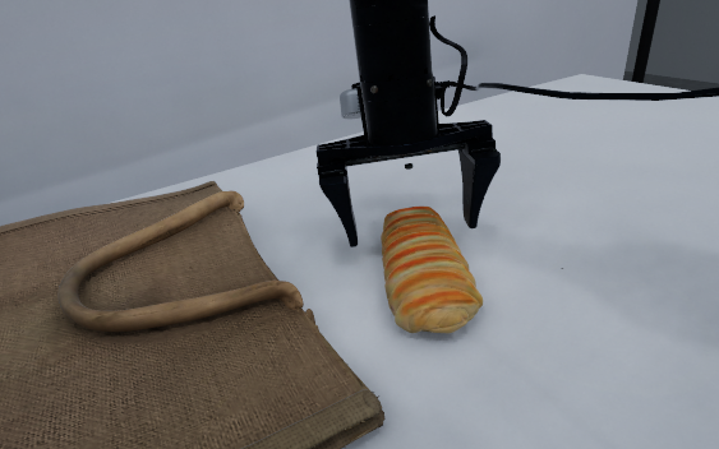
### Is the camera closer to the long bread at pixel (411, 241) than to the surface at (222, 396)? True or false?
false

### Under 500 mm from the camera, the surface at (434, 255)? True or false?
true

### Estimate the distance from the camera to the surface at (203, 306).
302 mm

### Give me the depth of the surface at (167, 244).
383 mm

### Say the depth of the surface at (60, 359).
275 mm

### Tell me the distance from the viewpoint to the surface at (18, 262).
376 mm

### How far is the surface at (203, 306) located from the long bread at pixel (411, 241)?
166 mm

